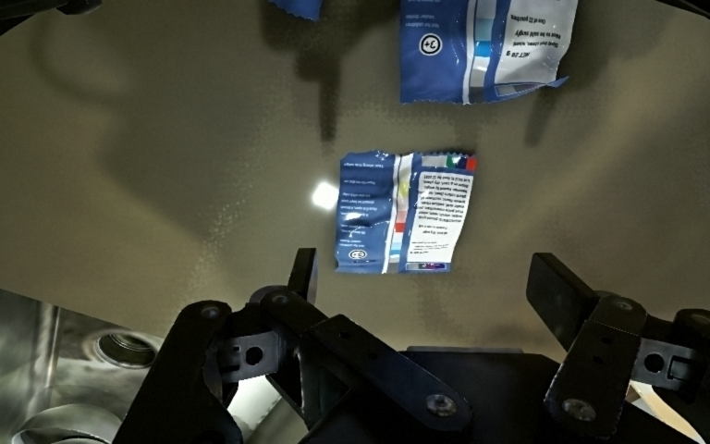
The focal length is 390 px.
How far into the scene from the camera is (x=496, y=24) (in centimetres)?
14.4

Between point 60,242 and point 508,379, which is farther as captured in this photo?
point 60,242

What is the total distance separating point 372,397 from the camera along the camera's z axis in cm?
7.6

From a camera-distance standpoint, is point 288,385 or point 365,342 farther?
point 288,385

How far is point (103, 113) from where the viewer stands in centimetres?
18.1

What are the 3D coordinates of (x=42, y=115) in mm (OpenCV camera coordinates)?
(-145, -50, 182)

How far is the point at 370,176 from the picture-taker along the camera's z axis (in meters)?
0.195

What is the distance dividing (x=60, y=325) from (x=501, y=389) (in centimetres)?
65.7

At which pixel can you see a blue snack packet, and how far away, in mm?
(406, 201), 199 mm

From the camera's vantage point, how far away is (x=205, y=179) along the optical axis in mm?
201

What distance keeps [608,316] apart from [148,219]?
0.707ft

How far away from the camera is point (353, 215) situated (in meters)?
0.201

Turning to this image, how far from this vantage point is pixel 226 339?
0.105 meters

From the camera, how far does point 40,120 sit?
183 millimetres

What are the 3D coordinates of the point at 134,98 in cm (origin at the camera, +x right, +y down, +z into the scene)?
(-10.0, -5.6, 17.7)

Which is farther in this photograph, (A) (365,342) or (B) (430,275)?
(B) (430,275)

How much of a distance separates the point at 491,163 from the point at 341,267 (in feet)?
0.328

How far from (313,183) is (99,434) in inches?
26.84
